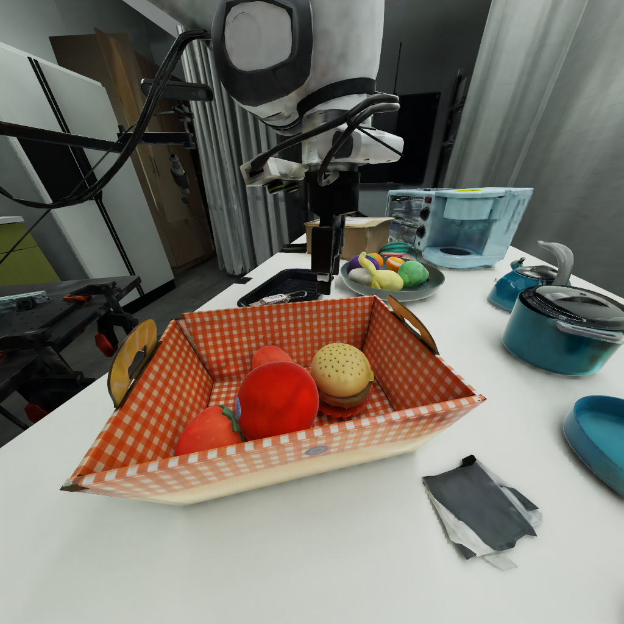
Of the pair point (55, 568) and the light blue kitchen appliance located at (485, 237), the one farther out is the light blue kitchen appliance located at (485, 237).
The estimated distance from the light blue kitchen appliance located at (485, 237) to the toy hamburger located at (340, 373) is 67.5 cm.
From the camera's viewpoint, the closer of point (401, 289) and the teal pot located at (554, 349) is the teal pot located at (554, 349).
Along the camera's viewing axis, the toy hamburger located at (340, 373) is 21.5 cm out.
